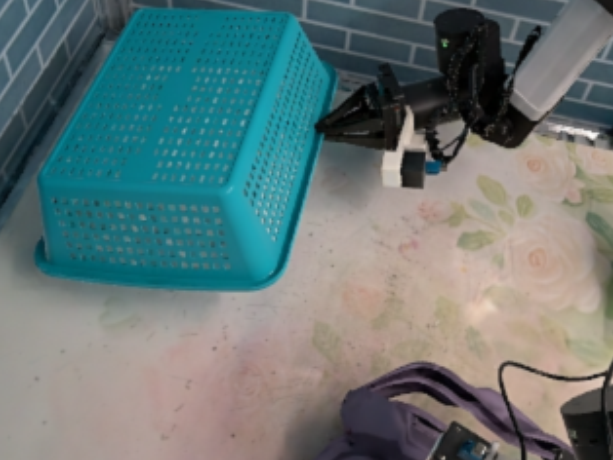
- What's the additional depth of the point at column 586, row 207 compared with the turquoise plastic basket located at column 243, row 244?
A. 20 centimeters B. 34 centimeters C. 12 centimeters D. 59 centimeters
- A
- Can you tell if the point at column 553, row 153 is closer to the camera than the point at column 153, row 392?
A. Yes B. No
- B
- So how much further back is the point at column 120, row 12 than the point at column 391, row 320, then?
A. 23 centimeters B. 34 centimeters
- A
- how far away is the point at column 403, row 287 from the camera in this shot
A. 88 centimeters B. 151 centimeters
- A
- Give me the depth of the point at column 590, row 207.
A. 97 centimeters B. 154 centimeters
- A
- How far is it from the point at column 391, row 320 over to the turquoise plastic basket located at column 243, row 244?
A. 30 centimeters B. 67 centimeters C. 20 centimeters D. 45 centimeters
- C
